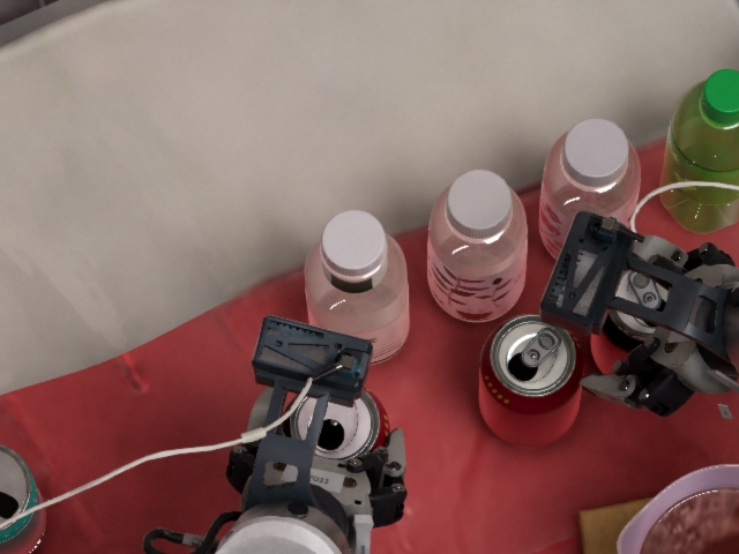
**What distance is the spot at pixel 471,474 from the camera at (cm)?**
242

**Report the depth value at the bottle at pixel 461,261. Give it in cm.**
232

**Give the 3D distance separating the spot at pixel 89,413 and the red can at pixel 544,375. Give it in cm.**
32

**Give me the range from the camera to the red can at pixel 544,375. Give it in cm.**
232

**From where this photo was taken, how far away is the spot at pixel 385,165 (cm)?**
248

